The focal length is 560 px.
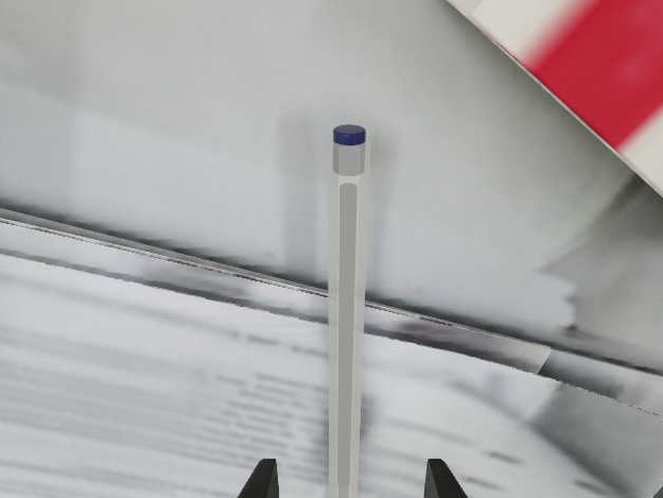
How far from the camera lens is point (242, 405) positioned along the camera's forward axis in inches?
5.57

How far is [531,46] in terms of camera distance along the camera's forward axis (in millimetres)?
73

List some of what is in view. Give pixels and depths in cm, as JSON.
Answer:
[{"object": "clear pen", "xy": [350, 255], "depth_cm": 11.1}]

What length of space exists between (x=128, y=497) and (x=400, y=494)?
7.7 centimetres

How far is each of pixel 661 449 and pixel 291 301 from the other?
0.098 m

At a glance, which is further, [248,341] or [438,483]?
[248,341]

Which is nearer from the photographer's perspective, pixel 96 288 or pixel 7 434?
pixel 96 288

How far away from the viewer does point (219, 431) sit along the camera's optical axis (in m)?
0.146

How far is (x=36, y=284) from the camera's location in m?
0.124

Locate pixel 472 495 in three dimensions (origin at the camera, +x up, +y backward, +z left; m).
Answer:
(-0.069, -0.155, -0.039)

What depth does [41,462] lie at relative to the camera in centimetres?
15.3

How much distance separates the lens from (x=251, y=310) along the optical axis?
12.7cm

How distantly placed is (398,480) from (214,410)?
0.181 feet

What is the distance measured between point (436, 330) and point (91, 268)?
81mm

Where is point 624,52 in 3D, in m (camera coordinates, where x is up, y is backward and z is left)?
(0.026, -0.073, -0.038)

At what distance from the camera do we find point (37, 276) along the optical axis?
0.403ft

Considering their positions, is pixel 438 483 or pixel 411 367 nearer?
pixel 438 483

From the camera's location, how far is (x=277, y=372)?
0.136 m
